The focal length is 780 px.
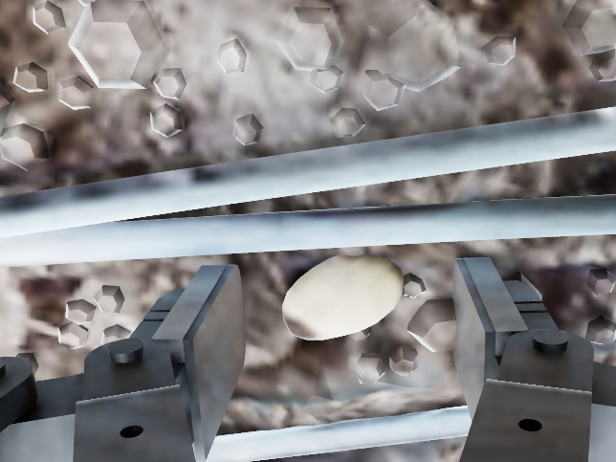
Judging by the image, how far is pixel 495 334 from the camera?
4.64 inches

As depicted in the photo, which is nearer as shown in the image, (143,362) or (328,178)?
(143,362)

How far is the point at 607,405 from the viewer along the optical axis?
103mm

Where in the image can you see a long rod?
[129, 241]

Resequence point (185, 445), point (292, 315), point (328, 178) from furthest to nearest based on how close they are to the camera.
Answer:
point (292, 315) > point (328, 178) > point (185, 445)

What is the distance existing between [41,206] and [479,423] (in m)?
0.088

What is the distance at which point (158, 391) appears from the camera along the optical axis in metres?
0.093

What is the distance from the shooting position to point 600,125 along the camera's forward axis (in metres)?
0.128

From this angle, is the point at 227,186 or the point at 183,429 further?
the point at 227,186

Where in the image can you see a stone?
(344, 301)

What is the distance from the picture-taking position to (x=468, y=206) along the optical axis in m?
0.144

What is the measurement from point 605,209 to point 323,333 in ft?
0.189

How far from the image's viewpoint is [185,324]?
4.96 inches

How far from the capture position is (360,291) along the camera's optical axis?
0.149 metres

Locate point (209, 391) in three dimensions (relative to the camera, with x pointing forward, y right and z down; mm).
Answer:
(130, -16, 27)

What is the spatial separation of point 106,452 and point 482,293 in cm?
7.3

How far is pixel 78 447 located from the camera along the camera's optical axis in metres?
0.082

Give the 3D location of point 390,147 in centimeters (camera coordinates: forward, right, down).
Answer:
(13.2, 1.4, -1.4)

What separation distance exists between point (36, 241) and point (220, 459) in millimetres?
60
